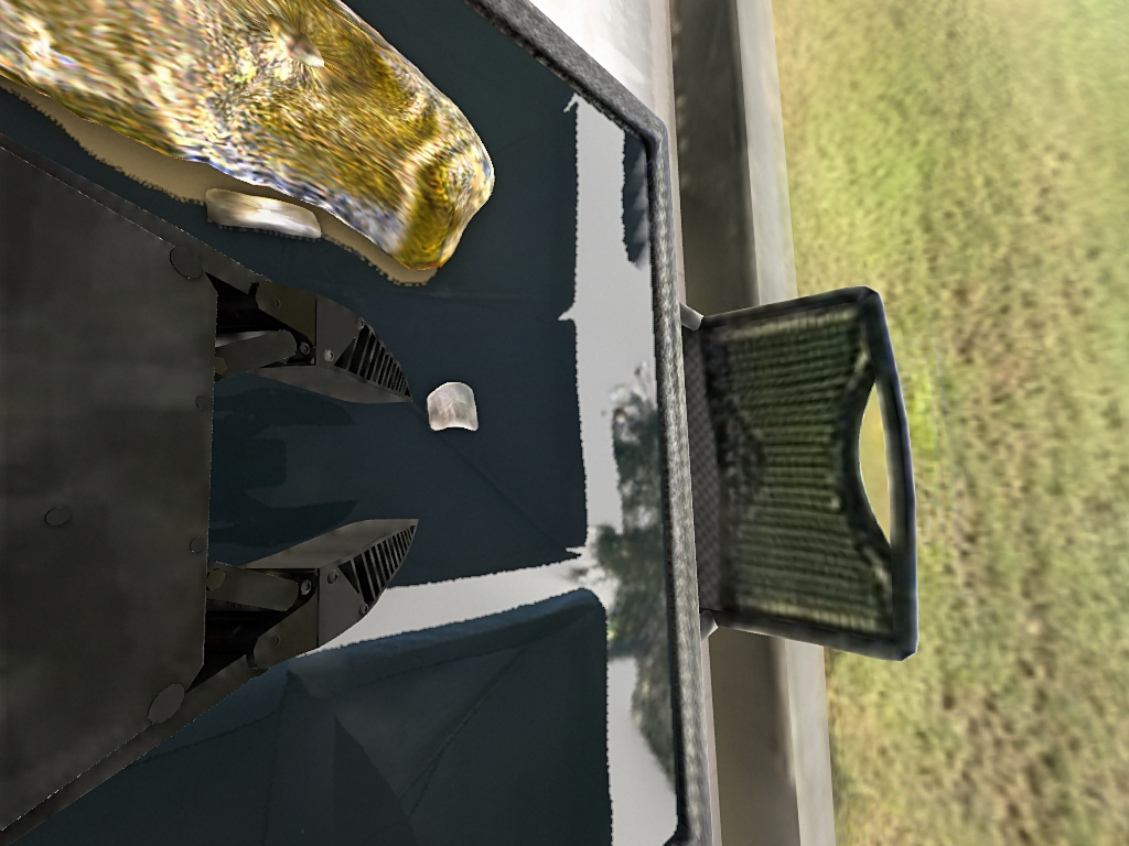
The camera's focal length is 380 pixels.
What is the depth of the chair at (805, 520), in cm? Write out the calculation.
Physical span ≈ 46.8 cm
Opposite edges: (791, 299), (813, 644)
Apparent span = √((813 − 791)² + (644 − 299)²) = 346 px
Distance = focal length × physical span / apparent span = 380 × 46.8 / 346 = 51.4 cm
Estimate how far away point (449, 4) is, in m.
0.281
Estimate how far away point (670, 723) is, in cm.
36.2
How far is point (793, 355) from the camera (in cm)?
55.0
